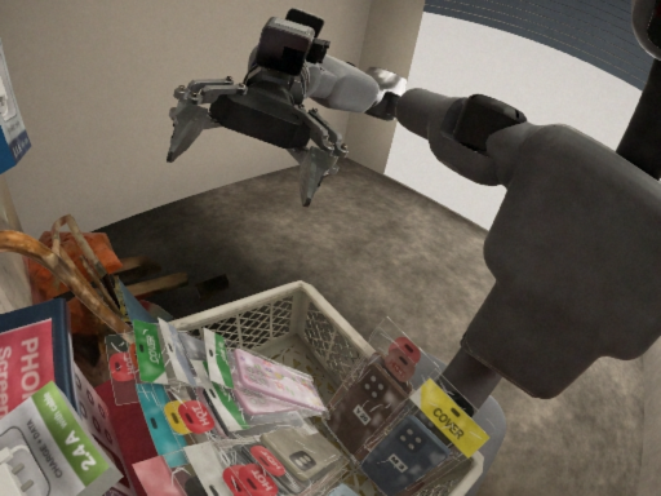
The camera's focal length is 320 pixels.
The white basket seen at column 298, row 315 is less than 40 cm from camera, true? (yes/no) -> No.
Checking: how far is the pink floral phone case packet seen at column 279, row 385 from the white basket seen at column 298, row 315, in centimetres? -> 18.1
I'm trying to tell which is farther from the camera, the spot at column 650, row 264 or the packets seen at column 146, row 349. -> packets seen at column 146, row 349
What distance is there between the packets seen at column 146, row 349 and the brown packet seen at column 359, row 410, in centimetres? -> 30.0
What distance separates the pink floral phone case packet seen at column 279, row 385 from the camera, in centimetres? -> 43.1
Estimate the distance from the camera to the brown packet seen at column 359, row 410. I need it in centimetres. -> 42.1
